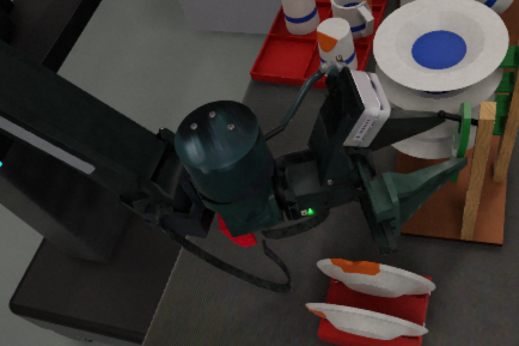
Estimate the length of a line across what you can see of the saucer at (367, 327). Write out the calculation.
Real size: about 10.6 cm
Edge pixels: (309, 310), (418, 335)
Apparent size = sqrt((418 - 309)^2 + (335 - 310)^2) = 112 px
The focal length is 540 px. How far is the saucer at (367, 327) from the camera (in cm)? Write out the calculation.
Distance = focal length * real size / apparent size = 540 * 10.6 / 112 = 51.1 cm
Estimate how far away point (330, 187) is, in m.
0.437
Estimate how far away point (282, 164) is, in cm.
44.0
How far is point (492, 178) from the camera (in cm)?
62.6
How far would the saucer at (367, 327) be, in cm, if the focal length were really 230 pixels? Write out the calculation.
Distance = focal length * real size / apparent size = 230 * 10.6 / 112 = 21.8 cm
